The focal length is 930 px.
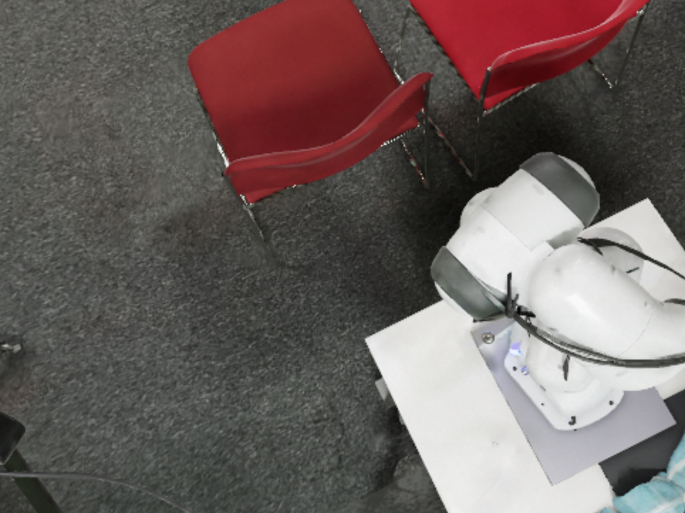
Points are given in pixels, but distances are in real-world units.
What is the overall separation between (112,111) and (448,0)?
1.063 metres

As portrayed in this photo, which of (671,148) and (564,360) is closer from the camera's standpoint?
(564,360)

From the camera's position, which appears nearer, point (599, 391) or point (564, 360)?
point (564, 360)

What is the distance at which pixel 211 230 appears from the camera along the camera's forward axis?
2.584 meters

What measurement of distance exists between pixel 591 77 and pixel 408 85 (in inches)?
38.92

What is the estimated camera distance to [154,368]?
8.203 feet

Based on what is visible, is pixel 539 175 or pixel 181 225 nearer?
pixel 539 175

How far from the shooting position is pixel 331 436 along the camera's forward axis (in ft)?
7.962

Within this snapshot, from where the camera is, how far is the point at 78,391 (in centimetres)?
249.9

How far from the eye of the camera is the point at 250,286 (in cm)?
253.8

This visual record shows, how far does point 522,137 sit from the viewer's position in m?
2.591

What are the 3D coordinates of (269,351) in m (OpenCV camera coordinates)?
(-0.197, 0.255, 2.491)

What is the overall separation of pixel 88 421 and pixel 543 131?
147.5 cm

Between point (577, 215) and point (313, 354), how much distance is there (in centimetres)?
151.4

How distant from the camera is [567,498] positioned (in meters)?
1.637

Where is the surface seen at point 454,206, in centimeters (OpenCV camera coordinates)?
(30.7, -13.7, 255.5)

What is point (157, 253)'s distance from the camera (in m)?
2.578
